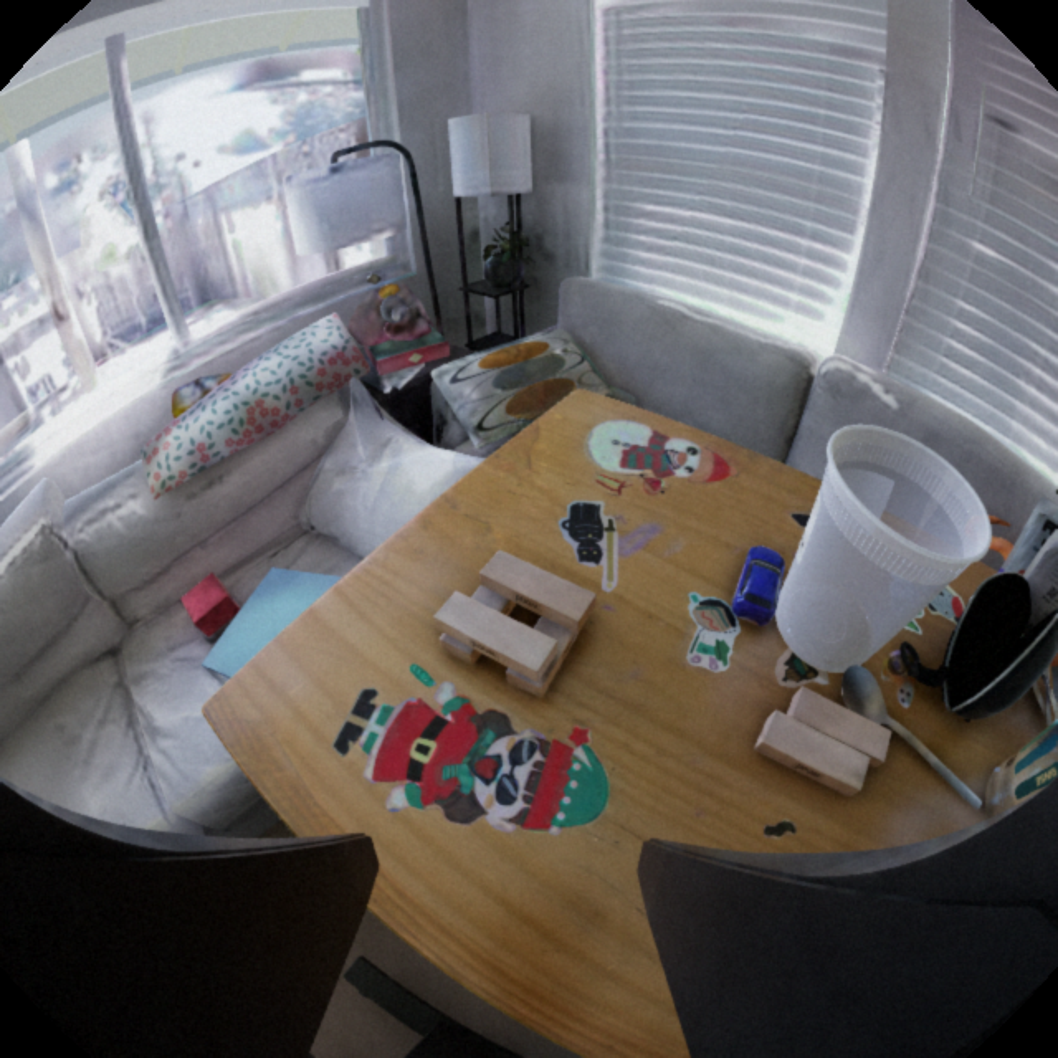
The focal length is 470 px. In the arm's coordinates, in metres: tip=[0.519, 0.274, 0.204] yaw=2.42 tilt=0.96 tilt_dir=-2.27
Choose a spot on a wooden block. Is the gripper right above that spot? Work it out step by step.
Wooden block: at (804, 698)
Spot straight below the gripper: (528, 881)
Gap right in the picture ≈ 0.174 m
Gap up in the picture ≈ 0.090 m
Picture right, in the arm's axes = (cos(yaw), sin(yaw)) = (cos(2.42), sin(2.42)) = (-0.751, 0.661)
Picture up, in the arm's axes = (-sin(yaw), cos(yaw)) = (-0.661, -0.751)
Move = gap right * picture right + gap up * picture up = 0.174 * (-0.751, 0.661) + 0.090 * (-0.661, -0.751) = (-0.190, 0.047) m
New position = tip + move = (0.519, 0.274) + (-0.190, 0.047) = (0.329, 0.321) m
Length of the move = sqrt((-0.190)^2 + 0.047^2) = 0.196 m
Lined up (within 0.02 m)? 0.196 >= 0.02, so no
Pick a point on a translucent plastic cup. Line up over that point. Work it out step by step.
Translucent plastic cup: at (872, 528)
Spot straight below the gripper: (528, 881)
Gap right in the picture ≈ 0.174 m
Gap up in the picture ≈ 0.126 m
Picture right, in the arm's axes = (cos(yaw), sin(yaw)) = (cos(2.42), sin(2.42)) = (-0.751, 0.661)
Picture up, in the arm's axes = (-sin(yaw), cos(yaw)) = (-0.661, -0.751)
Move = gap right * picture right + gap up * picture up = 0.174 * (-0.751, 0.661) + 0.126 * (-0.661, -0.751) = (-0.214, 0.020) m
New position = tip + move = (0.519, 0.274) + (-0.214, 0.020) = (0.305, 0.294) m
Length of the move = sqrt((-0.214)^2 + 0.020^2) = 0.215 m
Already lined up (within 0.02 m)? 0.215 >= 0.02, so no
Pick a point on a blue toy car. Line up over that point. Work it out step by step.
Blue toy car: at (762, 587)
Spot straight below the gripper: (528, 881)
Gap right in the picture ≈ 0.164 m
Gap up in the picture ≈ 0.174 m
Picture right, in the arm's axes = (cos(yaw), sin(yaw)) = (cos(2.42), sin(2.42)) = (-0.751, 0.661)
Picture up, in the arm's axes = (-sin(yaw), cos(yaw)) = (-0.661, -0.751)
Move = gap right * picture right + gap up * picture up = 0.164 * (-0.751, 0.661) + 0.174 * (-0.661, -0.751) = (-0.238, -0.022) m
New position = tip + move = (0.519, 0.274) + (-0.238, -0.022) = (0.281, 0.252) m
Length of the move = sqrt((-0.238)^2 + (-0.022)^2) = 0.239 m
Already lined up (within 0.02 m)? 0.239 >= 0.02, so no
